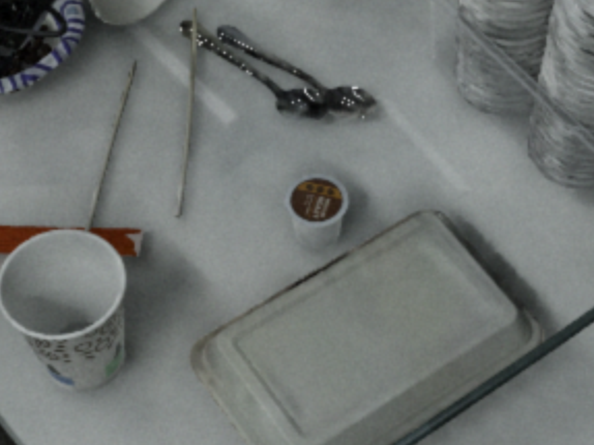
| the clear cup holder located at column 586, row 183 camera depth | 118.5 cm |
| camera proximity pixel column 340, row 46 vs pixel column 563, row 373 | pixel column 563, row 373 |
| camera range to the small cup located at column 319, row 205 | 116.5 cm |
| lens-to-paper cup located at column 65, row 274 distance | 111.2 cm |
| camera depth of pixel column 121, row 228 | 120.9 cm |
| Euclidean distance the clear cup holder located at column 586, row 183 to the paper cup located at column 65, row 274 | 41.9 cm |
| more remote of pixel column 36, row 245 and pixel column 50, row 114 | pixel column 50, row 114 |
